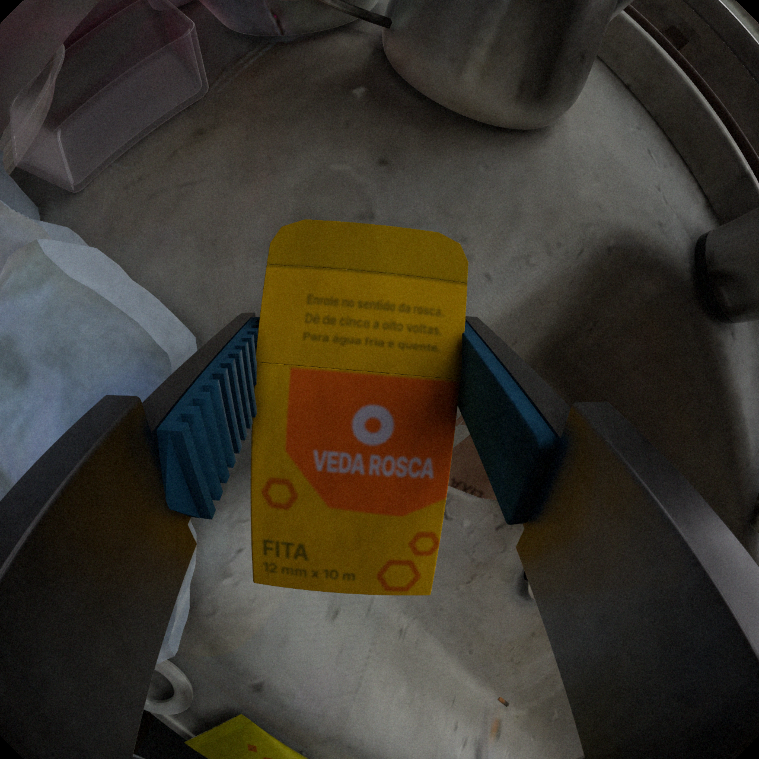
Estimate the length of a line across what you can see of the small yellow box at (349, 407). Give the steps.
Physical size ≈ 4.3 cm
Opposite edges: (255, 400), (456, 416)
Size in the image = √((456 - 255)² + (416 - 400)²) = 202 px
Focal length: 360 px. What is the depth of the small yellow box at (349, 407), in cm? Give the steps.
Distance = focal length × physical size / size in the image = 360 × 4.3 / 202 = 7.7 cm
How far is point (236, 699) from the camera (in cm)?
12.9
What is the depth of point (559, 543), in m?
0.037
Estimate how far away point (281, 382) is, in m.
0.072
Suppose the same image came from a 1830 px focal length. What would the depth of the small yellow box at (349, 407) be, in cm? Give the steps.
Distance = focal length × physical size / size in the image = 1830 × 4.3 / 202 = 39.0 cm
